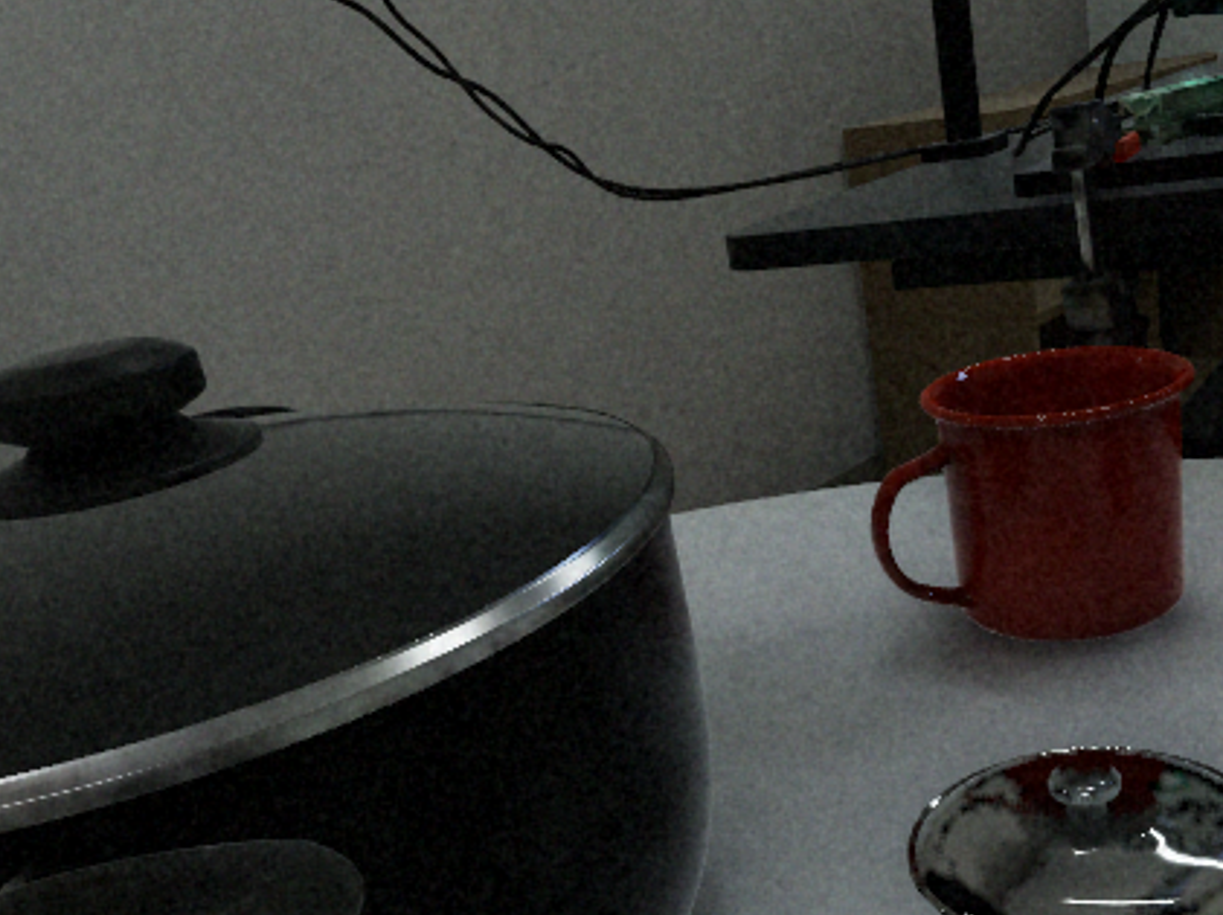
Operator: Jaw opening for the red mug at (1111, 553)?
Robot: ~100 mm.
